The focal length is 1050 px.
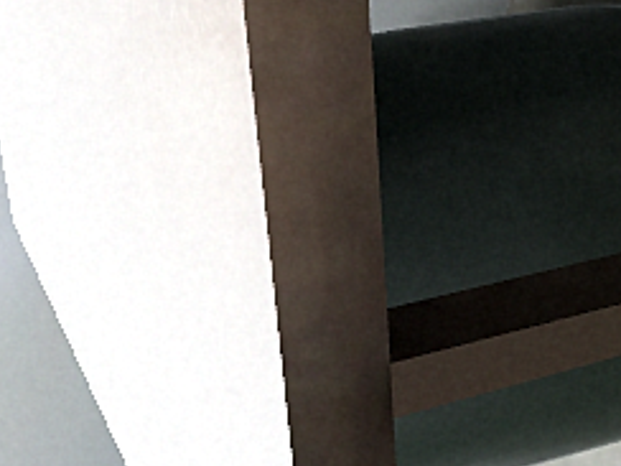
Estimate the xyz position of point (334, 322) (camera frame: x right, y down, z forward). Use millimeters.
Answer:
(4, 13, 153)

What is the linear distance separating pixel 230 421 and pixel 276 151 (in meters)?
0.067

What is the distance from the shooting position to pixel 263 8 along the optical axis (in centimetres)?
13.8

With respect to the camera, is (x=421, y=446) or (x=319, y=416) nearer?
(x=319, y=416)

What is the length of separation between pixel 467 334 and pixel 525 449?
51.4cm

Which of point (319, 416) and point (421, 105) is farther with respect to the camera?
point (421, 105)

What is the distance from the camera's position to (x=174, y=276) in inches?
8.48

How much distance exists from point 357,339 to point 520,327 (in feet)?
1.093

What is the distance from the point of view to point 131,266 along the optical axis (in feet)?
0.869

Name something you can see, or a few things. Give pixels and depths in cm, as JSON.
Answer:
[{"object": "large plain wood panel", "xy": [197, 238], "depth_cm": 18.9}]

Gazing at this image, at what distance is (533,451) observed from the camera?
0.958 meters

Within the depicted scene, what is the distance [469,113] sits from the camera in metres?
0.906

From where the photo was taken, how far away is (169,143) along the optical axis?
19.6 cm

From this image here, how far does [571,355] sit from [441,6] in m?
0.916

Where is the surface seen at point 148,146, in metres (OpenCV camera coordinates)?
(-0.033, -0.018, 0.215)

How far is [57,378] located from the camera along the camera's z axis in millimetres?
1427

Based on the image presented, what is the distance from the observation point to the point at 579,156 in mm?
920
